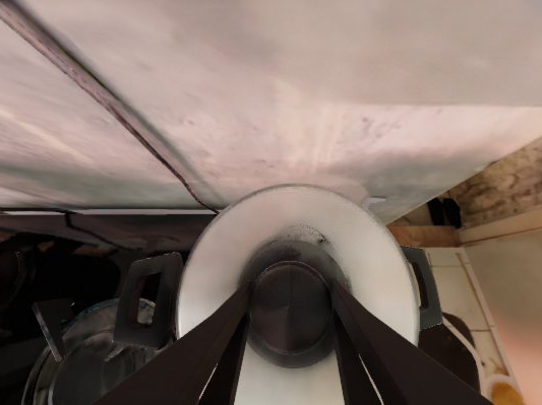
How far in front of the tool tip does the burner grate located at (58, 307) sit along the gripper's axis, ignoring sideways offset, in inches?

It's 5.0 inches.

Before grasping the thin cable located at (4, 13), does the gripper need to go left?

Yes

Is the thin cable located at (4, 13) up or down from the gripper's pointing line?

It's up.

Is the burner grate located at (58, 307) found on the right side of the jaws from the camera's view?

No

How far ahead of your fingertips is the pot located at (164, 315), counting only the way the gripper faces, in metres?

Approx. 0.039 metres.

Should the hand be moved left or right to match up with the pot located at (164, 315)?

left

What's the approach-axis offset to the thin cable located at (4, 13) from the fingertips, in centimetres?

The thin cable located at (4, 13): 4.6 centimetres.

